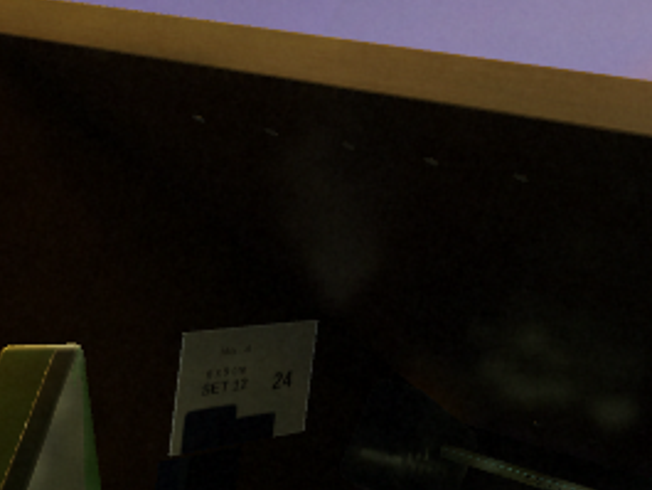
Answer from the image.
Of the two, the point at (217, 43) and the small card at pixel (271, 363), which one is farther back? small card at pixel (271, 363)
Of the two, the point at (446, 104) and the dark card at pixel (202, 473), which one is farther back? dark card at pixel (202, 473)
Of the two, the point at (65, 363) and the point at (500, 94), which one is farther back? point at (500, 94)
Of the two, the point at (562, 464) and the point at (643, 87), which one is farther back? point at (562, 464)
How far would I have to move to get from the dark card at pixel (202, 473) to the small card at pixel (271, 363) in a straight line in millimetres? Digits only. 59
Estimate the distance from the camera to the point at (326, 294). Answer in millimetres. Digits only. 687
